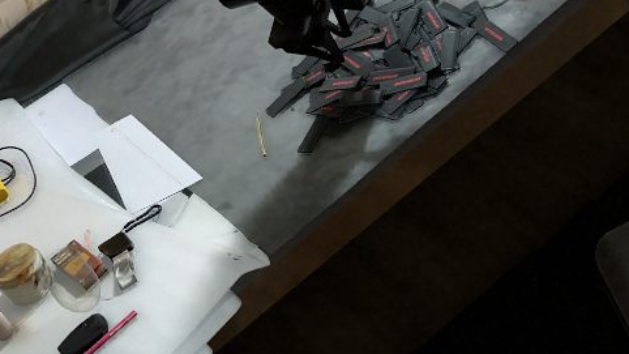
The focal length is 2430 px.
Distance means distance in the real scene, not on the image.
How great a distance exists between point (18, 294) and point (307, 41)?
49.4cm

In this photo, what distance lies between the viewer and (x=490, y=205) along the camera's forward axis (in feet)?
13.051

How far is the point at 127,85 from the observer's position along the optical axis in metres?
3.412

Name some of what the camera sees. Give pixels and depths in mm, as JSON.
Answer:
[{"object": "black label", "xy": [369, 97], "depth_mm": 3133}, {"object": "clear tumbler", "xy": [76, 290], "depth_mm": 3021}, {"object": "white paper offcut", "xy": [138, 162], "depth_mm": 3275}]

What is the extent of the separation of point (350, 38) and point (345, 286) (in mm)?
846

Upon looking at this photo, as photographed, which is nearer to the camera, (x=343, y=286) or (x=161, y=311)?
(x=161, y=311)

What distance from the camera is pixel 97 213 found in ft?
10.497

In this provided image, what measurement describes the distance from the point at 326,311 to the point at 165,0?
0.704 m

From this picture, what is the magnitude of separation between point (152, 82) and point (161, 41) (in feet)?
0.285

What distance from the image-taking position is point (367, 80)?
3.167 meters

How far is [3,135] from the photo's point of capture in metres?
3.417

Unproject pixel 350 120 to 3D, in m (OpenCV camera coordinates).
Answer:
(0.046, -0.072, 3.132)

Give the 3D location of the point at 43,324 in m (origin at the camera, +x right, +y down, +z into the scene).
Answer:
(-0.343, 0.187, 3.088)

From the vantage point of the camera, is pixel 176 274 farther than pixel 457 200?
No

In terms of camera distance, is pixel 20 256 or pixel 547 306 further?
pixel 547 306

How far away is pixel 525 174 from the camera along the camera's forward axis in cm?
399.3

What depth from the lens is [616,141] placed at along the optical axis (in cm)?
395.1

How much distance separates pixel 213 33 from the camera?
3.408 metres
